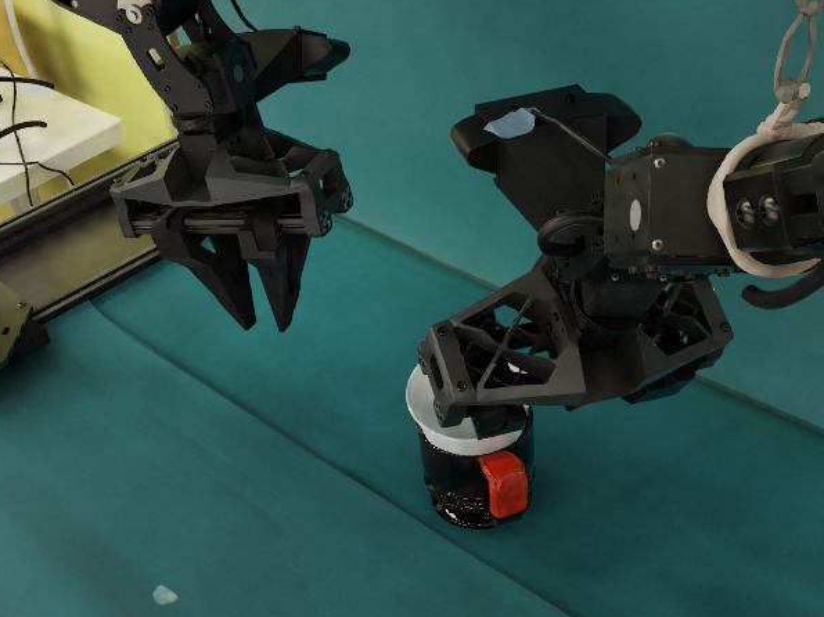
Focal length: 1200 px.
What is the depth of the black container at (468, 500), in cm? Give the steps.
Real span ≈ 7.2 cm
Edges: (423, 480), (535, 463)
Span in the image = √((535 − 423)² + (480 − 463)²) = 113 px
Distance = focal length × real span ÷ span in the image = 1200 × 7.2 ÷ 113 = 76.5 cm
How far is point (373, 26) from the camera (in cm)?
98.1
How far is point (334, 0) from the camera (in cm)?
100.4
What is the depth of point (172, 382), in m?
0.96
